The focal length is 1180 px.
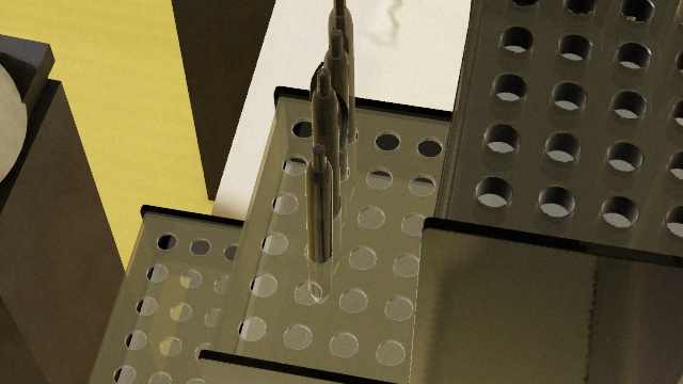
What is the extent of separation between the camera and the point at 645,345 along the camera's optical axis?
0.39 metres

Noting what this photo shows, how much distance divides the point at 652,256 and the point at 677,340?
0.05 m

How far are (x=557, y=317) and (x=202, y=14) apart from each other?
1156mm

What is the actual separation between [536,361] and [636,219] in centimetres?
7.8

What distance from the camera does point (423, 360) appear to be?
1.415 feet

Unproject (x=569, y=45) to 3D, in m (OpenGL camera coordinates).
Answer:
(0.077, 0.050, -0.399)

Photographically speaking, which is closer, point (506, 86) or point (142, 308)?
point (506, 86)

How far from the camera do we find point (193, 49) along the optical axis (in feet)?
5.08

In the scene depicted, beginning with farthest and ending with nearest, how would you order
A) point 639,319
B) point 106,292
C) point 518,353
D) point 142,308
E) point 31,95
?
point 106,292
point 31,95
point 142,308
point 518,353
point 639,319

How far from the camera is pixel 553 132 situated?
0.37 meters

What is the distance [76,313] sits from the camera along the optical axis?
0.92m

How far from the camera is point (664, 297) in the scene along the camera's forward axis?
0.36m

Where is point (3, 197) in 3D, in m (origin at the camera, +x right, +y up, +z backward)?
(-0.213, -0.004, -0.743)

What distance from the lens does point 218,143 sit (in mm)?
1730

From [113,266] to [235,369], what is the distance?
53.4cm

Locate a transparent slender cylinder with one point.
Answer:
(317, 239)

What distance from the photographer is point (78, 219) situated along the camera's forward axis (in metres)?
0.88

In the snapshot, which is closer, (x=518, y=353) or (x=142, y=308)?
(x=518, y=353)
